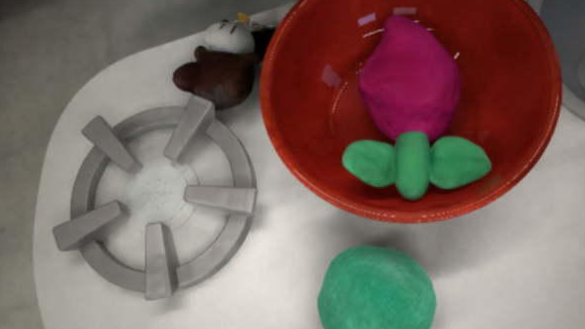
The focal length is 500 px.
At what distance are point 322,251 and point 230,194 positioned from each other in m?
0.071

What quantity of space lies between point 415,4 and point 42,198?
0.967 feet

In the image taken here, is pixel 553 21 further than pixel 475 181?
Yes

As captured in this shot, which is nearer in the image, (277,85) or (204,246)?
(277,85)

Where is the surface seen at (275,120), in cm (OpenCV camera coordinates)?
(-1.0, -2.4, 27.8)

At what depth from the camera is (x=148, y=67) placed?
1.292 ft

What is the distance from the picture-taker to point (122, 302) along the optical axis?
0.338m

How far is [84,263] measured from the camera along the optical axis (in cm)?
35.1

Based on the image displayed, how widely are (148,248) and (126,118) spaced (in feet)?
0.341

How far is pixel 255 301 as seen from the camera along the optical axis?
1.065ft

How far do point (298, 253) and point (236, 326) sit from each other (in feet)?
0.199

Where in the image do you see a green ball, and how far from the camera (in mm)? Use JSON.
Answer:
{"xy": [374, 303], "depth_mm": 254}

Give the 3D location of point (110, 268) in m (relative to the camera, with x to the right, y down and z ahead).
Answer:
(-0.120, 0.069, 0.334)

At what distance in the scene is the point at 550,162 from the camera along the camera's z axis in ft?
1.058

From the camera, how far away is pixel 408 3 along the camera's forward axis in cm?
31.4

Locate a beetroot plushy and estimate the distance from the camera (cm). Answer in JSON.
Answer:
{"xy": [418, 70], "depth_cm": 28.0}

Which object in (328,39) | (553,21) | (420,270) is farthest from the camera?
(553,21)

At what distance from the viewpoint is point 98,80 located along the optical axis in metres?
0.397

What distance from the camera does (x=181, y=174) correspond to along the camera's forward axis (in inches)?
13.61
